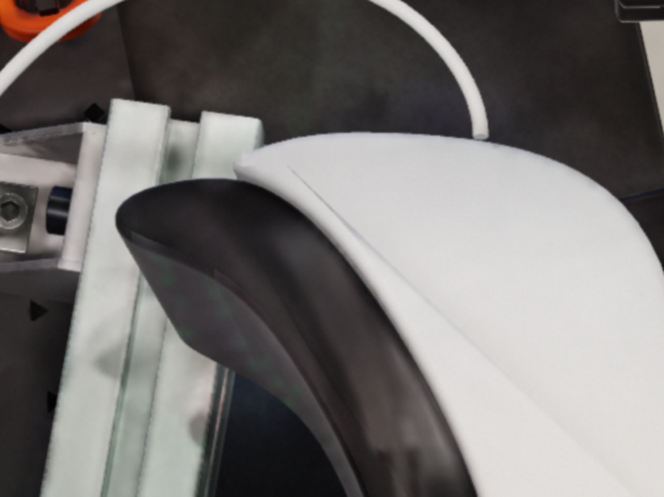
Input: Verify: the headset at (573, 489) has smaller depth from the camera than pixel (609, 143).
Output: Yes
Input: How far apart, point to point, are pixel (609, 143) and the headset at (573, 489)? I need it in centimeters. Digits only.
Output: 19.2
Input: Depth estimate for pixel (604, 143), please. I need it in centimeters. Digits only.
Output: 89.8
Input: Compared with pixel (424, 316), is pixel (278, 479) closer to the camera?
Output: No
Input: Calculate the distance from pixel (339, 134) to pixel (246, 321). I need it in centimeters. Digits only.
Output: 5.1
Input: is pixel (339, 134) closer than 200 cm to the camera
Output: Yes
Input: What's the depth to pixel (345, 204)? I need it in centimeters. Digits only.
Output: 74.4
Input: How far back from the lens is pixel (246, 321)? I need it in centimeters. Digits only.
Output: 76.6
